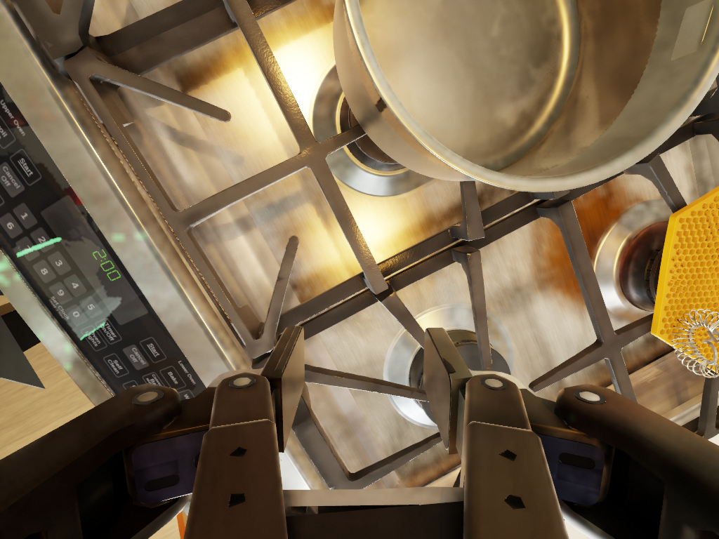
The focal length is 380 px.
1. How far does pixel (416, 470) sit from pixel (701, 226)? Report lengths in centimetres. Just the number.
34.0
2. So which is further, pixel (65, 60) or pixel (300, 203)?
pixel (300, 203)
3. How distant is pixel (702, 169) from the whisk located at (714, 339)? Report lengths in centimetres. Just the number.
19.8
